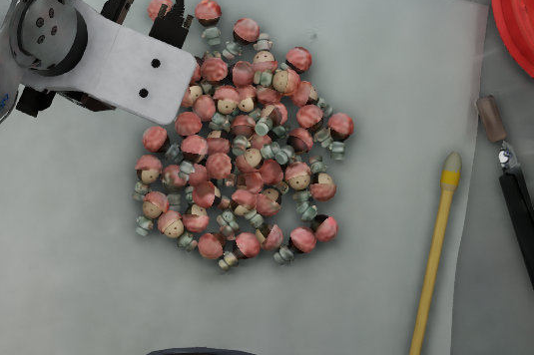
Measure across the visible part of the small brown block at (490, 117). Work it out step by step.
Real size ~ 3.3 cm
Endpoints: (483, 96), (498, 140)
Size in the image = sqrt((498 - 483)**2 + (140 - 96)**2) = 46 px
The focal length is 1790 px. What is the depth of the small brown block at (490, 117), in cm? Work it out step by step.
Distance from the camera = focal length * real size / size in the image = 1790 * 3.3 / 46 = 128.4 cm
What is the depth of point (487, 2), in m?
1.300
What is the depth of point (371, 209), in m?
1.283
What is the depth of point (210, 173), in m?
1.269
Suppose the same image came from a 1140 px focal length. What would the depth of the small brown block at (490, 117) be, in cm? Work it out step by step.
Distance from the camera = focal length * real size / size in the image = 1140 * 3.3 / 46 = 81.8 cm
